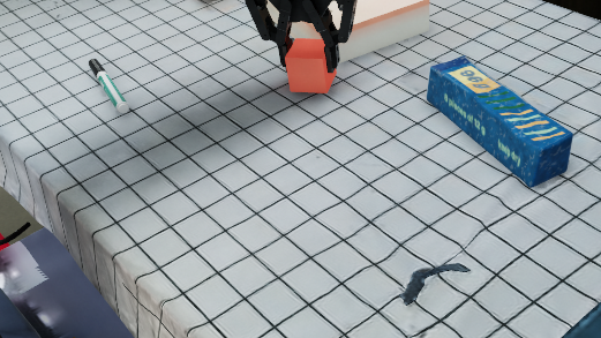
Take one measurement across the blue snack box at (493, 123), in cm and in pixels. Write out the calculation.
True size ≈ 6.9 cm
Edge pixels: (478, 143), (518, 94)
Size in the image = √((518 − 478)² + (143 − 94)²) = 63 px
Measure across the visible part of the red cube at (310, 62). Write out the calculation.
True size ≈ 6.7 cm
Edge pixels: (310, 39), (310, 91)
Size in the image = 91 − 39 = 52 px
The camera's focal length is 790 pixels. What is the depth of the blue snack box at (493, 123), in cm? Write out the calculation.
Distance = focal length × true size / size in the image = 790 × 6.9 / 63 = 86.5 cm
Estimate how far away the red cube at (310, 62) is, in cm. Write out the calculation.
Distance = focal length × true size / size in the image = 790 × 6.7 / 52 = 101.8 cm
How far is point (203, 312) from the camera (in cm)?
71.6
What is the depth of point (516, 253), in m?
0.742
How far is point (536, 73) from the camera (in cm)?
99.0
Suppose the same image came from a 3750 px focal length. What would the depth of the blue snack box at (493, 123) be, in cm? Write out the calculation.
Distance = focal length × true size / size in the image = 3750 × 6.9 / 63 = 410.7 cm
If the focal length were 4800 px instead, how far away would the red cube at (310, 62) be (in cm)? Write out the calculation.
Distance = focal length × true size / size in the image = 4800 × 6.7 / 52 = 618.5 cm
